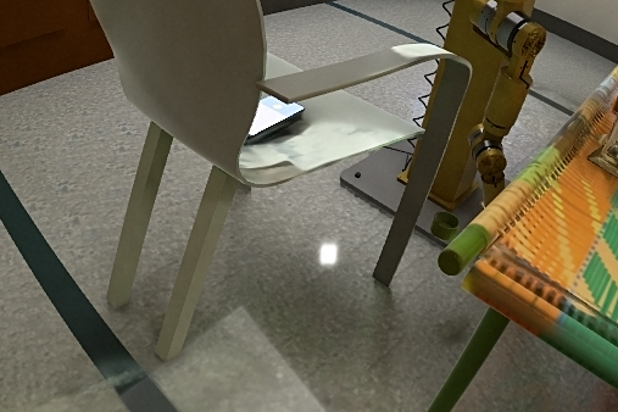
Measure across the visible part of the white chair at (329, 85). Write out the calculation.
Actual span ~ 54.7 cm
Edges: (139, 110), (471, 67)
Apparent span = sqrt((471 - 139)**2 + (110 - 67)**2) = 335 px
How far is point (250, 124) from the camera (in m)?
0.654
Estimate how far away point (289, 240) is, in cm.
129.4
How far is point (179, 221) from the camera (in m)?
1.300
